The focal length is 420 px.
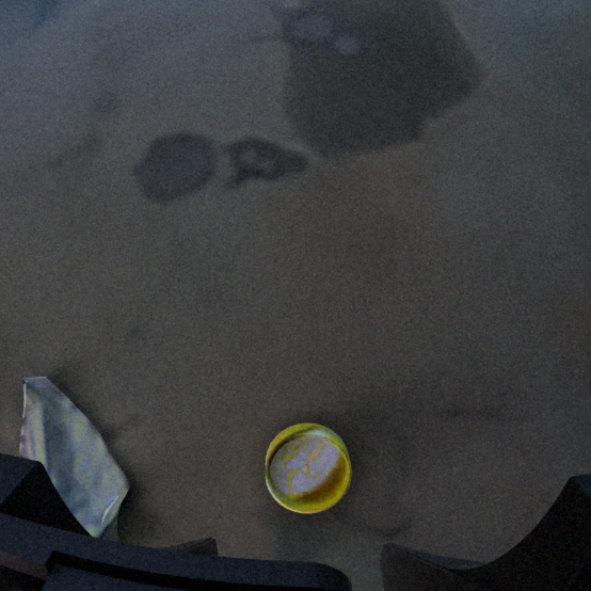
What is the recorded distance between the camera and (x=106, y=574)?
0.102 ft

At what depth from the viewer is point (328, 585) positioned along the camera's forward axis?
31 mm

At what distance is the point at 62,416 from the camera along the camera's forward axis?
0.18 m

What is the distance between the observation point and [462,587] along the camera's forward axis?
0.219 ft

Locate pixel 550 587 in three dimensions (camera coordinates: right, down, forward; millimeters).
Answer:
(37, 41, 42)

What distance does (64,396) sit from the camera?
0.19 metres

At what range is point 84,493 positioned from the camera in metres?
0.18

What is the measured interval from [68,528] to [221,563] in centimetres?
3.3

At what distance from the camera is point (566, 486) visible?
0.145 feet

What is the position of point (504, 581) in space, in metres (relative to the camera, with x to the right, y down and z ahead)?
(0.036, 0.049, 0.054)

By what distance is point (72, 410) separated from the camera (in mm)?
181
